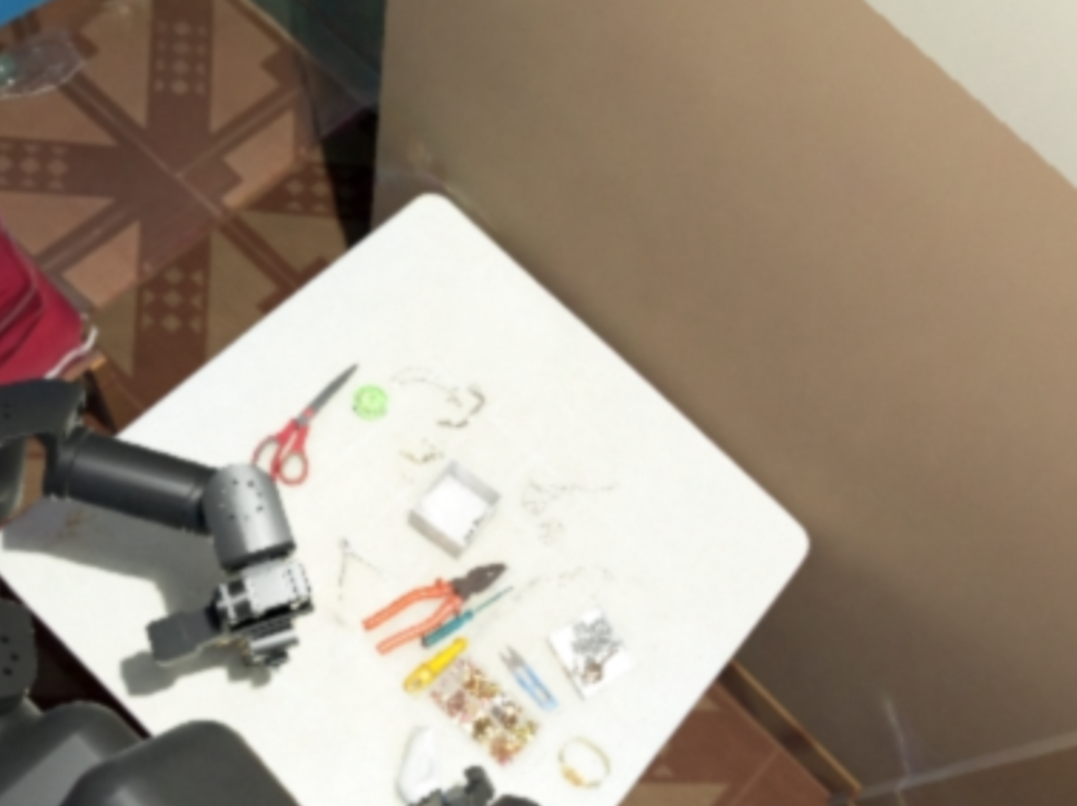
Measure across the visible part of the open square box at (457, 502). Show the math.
Actual span: about 10.9 cm
Endpoints: (430, 540), (479, 475)
Span in pixels = sqrt((479 - 430)^2 + (540 - 475)^2) = 81 px
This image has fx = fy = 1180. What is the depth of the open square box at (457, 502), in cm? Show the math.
Depth = focal length * actual span / span in pixels = 1180 * 10.9 / 81 = 158.8 cm
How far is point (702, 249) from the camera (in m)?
1.447
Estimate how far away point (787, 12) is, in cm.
111.3
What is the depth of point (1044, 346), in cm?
115.2
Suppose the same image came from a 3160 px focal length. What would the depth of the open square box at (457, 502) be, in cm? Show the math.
Depth = focal length * actual span / span in pixels = 3160 * 10.9 / 81 = 425.2 cm
